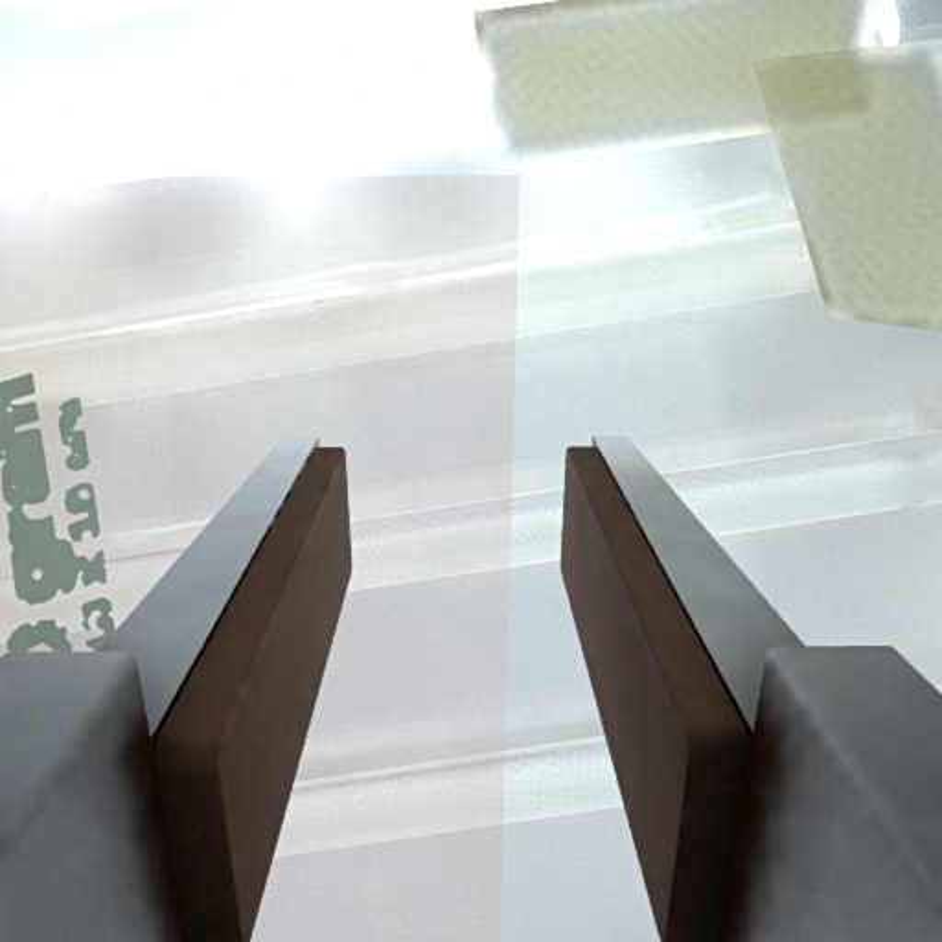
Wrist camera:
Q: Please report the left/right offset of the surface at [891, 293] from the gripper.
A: right 61 mm
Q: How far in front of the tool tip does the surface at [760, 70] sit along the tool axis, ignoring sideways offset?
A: 50 mm
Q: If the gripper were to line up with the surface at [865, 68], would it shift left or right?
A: right
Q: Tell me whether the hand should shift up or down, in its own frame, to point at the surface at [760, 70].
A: up
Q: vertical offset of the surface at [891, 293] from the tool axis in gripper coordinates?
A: up 19 mm
